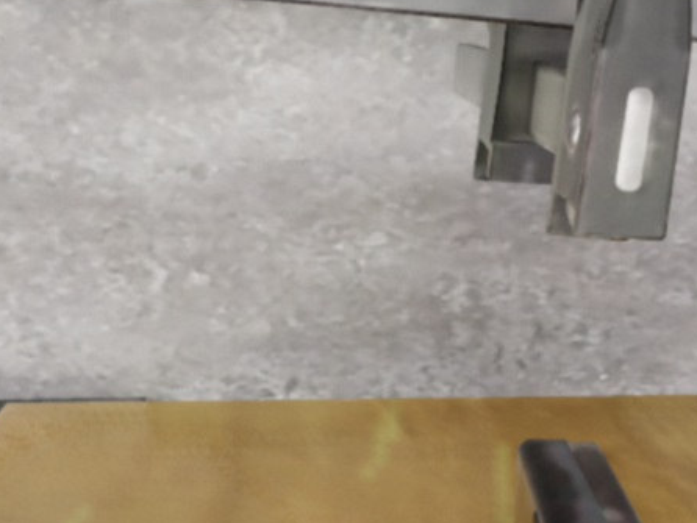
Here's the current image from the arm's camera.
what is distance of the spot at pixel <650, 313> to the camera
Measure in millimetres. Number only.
1029

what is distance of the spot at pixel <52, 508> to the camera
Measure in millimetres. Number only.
244

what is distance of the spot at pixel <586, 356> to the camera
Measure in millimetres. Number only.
1036

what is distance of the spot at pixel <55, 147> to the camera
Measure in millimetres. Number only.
991

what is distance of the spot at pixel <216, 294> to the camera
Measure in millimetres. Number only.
1019

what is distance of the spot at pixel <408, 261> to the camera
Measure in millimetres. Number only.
1016

